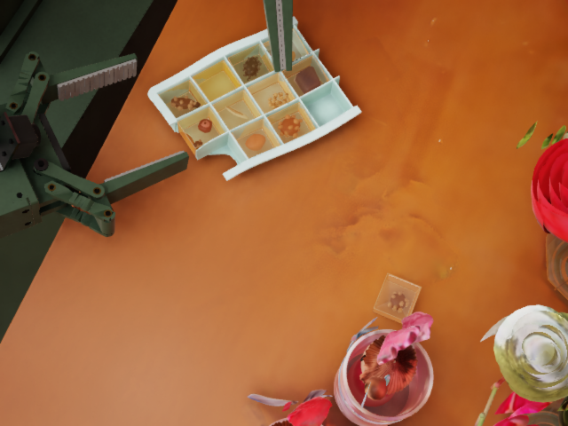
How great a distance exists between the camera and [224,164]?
737mm

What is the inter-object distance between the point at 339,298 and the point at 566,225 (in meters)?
0.273

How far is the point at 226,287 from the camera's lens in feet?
2.301

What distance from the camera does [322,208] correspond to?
72.6 centimetres

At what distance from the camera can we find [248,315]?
694 mm

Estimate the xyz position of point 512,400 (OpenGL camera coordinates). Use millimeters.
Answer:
(123, -101, -469)

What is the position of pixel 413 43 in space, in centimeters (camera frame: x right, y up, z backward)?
(11.6, 15.2, -78.0)

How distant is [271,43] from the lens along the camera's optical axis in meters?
0.701

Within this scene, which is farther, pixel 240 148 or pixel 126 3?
pixel 126 3

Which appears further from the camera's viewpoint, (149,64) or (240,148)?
(149,64)

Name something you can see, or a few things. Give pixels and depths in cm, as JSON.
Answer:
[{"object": "light blue tray", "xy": [329, 116], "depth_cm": 74.9}, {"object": "clear block", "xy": [250, 140], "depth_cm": 72.3}, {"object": "pink pot", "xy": [378, 372], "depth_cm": 57.1}, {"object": "transparent block", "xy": [232, 114], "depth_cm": 73.0}]

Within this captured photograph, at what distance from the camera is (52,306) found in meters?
0.692

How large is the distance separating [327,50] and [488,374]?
313 mm

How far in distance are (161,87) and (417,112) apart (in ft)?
0.726

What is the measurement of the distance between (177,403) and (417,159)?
28.4 centimetres

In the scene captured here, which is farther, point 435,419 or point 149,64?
point 149,64

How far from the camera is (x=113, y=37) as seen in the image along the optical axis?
125.2 centimetres

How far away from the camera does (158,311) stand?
0.693 meters
